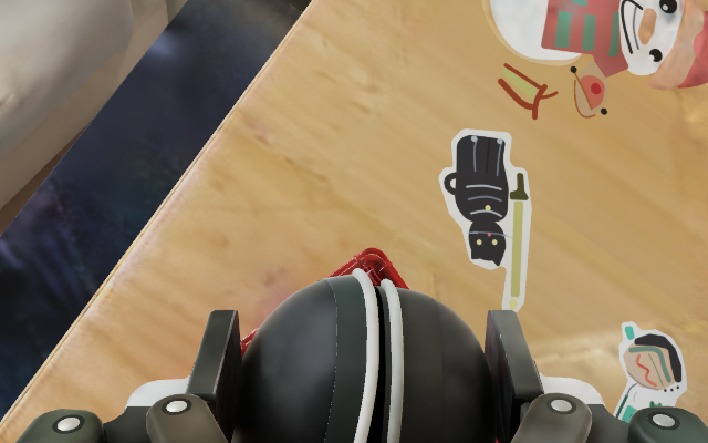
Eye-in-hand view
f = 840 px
Prompt: Next, the distance between the spot at (409, 83) and the spot at (136, 199). [centimeters] Just the number.
Response: 56.5

Prompt: What's the camera's distance to the spot at (136, 199) (centimeters)? Just the number.
Response: 92.9

Prompt: Can you tell how far the spot at (540, 199) is from the camera (centimeters)? Just the number.
Response: 43.7

Prompt: Camera-to-spot at (409, 83) range (centimeters)? Just the number.
Response: 43.5

Prompt: How far from the camera would you say the spot at (326, 435) is (centimeters)? Just the number.
Response: 17.2

Prompt: Distance from the spot at (326, 435) to the spot at (358, 162) (centimeters)? Just the number.
Response: 26.1

